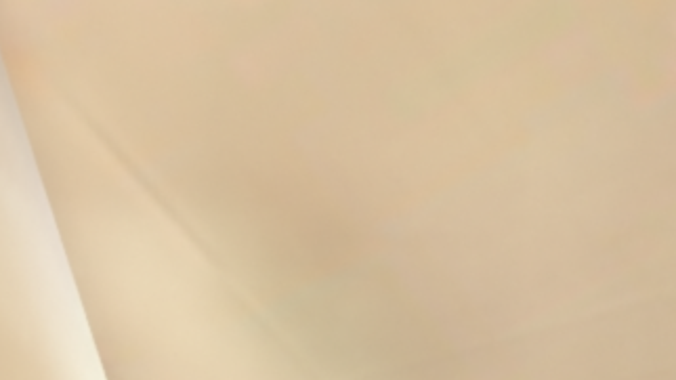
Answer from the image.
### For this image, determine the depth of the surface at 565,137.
around 92 mm

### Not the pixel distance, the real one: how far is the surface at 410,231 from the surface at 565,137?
around 16 mm

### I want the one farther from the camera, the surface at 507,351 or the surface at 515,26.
the surface at 507,351

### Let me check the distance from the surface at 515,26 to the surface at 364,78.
around 13 mm

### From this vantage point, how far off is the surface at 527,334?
around 105 mm

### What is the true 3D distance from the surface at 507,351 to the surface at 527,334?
around 3 mm

